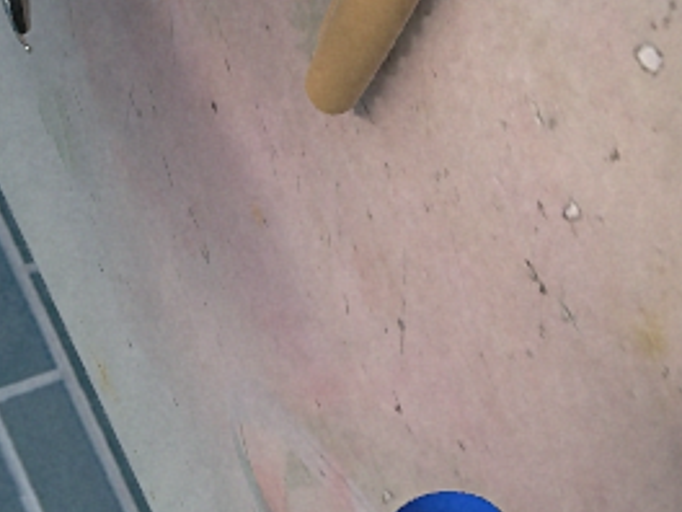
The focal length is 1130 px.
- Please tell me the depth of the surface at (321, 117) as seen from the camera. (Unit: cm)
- Depth: 26.5 cm.
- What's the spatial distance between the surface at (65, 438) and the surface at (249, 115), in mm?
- Looks like 337 mm.
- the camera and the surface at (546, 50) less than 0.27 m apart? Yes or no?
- yes
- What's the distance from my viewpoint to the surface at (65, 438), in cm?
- 59.1 cm or so.
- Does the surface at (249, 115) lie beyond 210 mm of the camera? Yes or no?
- yes
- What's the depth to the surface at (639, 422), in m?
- Estimated at 0.192 m.
